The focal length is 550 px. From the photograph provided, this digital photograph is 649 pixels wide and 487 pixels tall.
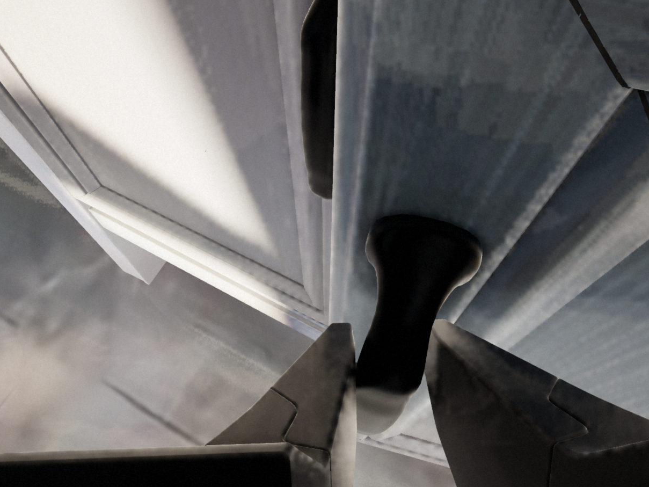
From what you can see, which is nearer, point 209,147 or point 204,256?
point 209,147

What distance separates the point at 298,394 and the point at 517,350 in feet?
0.323

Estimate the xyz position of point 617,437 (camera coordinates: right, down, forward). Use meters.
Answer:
(0.032, 0.021, 0.060)

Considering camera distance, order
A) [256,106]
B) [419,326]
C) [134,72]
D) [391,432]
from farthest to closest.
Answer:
[391,432]
[134,72]
[256,106]
[419,326]

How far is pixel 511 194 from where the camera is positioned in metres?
0.072

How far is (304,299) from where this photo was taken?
1.393 ft

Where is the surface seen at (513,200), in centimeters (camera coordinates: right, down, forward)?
(2.5, -0.6, 7.3)

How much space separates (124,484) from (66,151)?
42.0 cm

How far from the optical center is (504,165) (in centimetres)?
6.7

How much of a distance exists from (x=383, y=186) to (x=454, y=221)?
1.2cm

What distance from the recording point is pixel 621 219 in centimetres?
7.4

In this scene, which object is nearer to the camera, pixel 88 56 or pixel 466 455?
pixel 466 455

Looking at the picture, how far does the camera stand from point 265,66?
0.208 m

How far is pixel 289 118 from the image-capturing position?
0.737 feet

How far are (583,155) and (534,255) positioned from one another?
2.6cm

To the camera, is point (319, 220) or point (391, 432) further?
point (391, 432)

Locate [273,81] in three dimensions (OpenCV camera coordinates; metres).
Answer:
(-0.020, -0.063, 0.214)

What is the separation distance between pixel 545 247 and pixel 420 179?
2.5cm

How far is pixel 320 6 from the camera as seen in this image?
5.30 inches

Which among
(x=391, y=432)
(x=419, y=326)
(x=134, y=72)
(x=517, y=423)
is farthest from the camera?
(x=391, y=432)

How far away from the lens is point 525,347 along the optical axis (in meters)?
0.150

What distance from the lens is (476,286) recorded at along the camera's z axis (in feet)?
0.335
